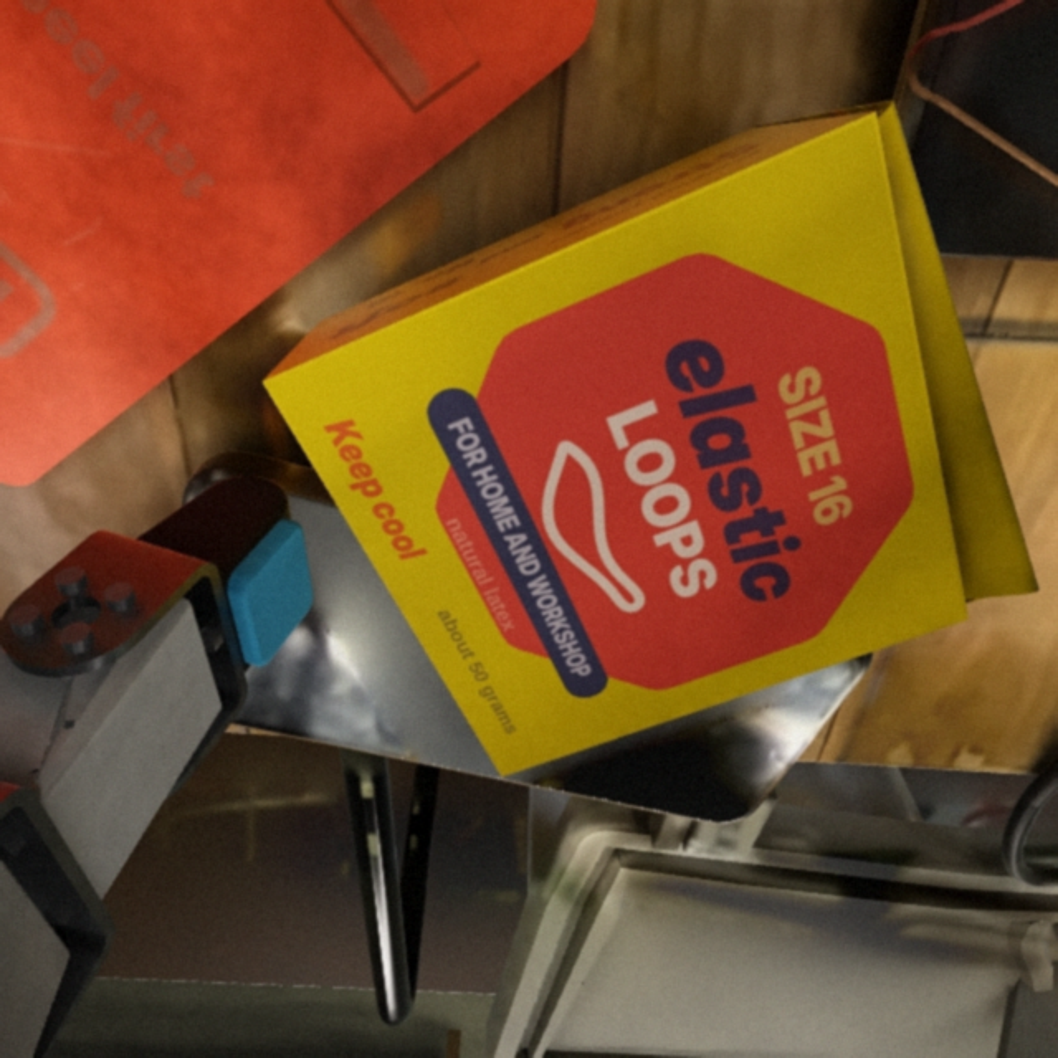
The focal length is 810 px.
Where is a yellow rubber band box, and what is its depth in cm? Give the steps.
Position in the image: (728, 379)
Opposite edges: (360, 542), (963, 338)
Span in pixels = sqrt((963 - 360)^2 + (542 - 338)^2) = 637 px
Physical span: about 8.9 cm
Depth = focal length * physical span / span in pixels = 810 * 8.9 / 637 = 11.3 cm
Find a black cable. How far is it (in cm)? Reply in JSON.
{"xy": [1022, 809], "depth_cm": 24.0}
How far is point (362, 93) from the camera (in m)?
0.132
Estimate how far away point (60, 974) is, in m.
0.106
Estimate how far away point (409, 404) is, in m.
0.110
